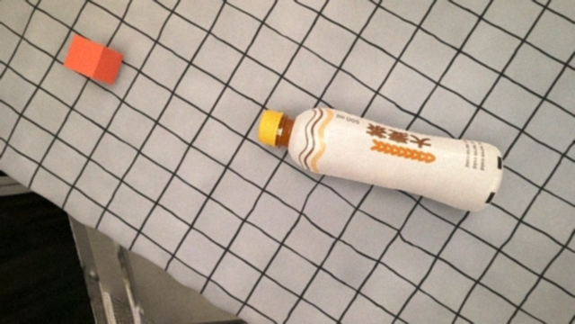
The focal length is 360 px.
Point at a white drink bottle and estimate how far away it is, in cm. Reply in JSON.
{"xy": [322, 139], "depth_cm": 31.9}
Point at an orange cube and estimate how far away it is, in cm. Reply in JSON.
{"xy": [95, 64], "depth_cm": 37.2}
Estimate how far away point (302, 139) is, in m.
0.326
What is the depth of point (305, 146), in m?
0.325
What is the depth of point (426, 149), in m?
0.315
